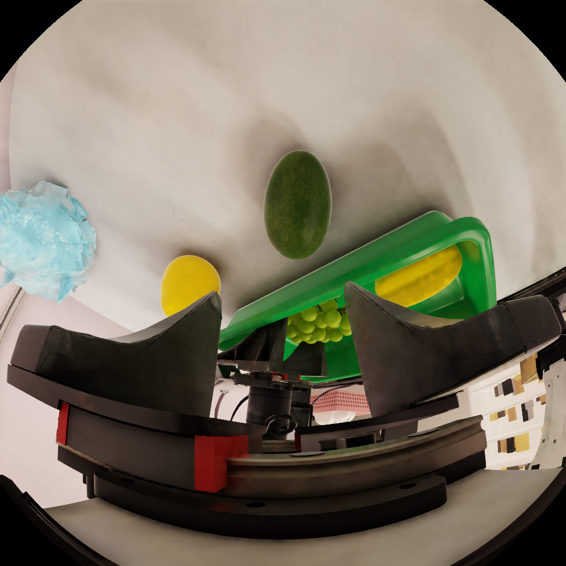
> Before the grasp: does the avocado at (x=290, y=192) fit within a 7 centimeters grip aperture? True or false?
true
